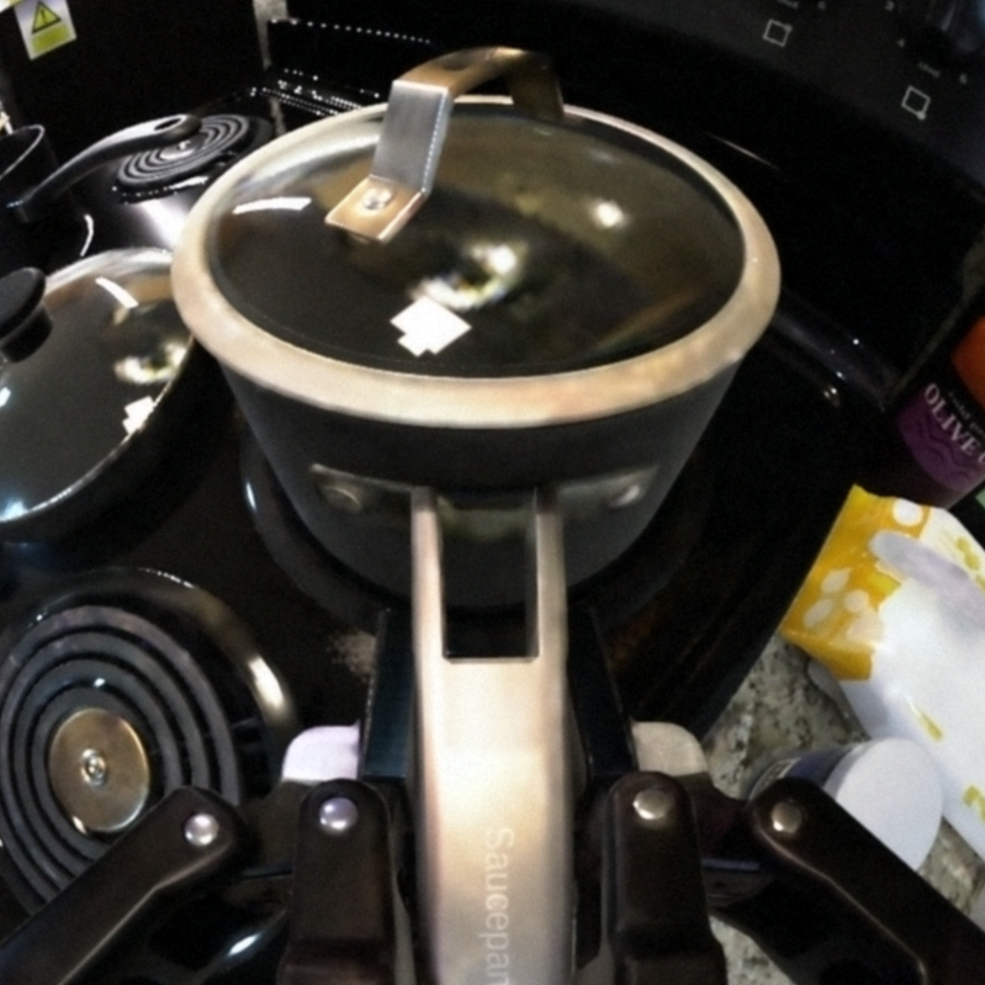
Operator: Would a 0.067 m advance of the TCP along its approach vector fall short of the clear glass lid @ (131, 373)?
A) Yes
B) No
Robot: A
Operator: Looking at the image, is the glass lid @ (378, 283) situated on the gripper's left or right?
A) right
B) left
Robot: B
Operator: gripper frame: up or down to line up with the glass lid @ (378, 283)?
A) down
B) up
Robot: B
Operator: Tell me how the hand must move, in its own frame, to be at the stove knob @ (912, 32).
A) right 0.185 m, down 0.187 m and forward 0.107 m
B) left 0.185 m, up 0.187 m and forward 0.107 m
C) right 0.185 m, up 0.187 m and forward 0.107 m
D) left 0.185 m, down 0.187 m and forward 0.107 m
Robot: C
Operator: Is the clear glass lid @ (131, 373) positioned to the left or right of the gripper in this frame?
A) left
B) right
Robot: A
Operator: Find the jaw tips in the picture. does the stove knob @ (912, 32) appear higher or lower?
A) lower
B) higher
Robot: B
